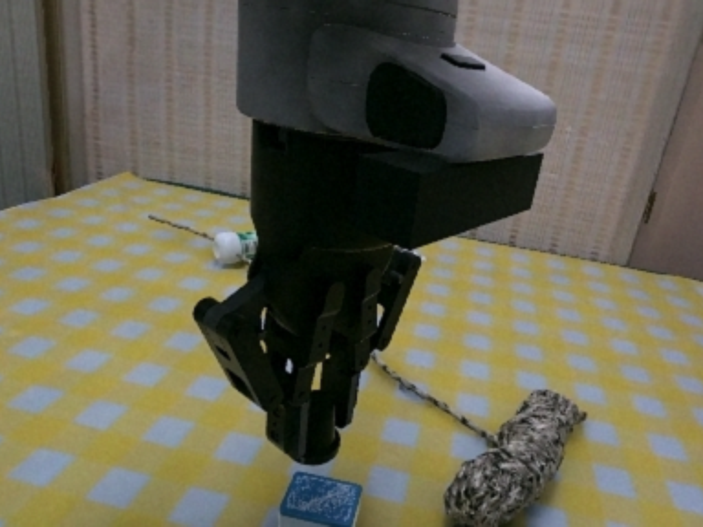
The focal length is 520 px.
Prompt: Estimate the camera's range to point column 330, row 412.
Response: approximately 287 millimeters

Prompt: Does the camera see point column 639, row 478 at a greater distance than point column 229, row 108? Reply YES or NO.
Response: NO

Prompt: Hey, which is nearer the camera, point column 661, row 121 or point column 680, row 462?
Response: point column 680, row 462

